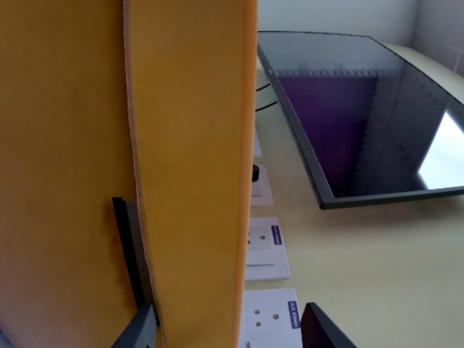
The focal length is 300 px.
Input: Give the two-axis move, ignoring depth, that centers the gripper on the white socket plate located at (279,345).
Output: Right: 67 millimetres / down: 216 millimetres
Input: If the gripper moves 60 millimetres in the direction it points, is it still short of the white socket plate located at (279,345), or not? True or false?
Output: True
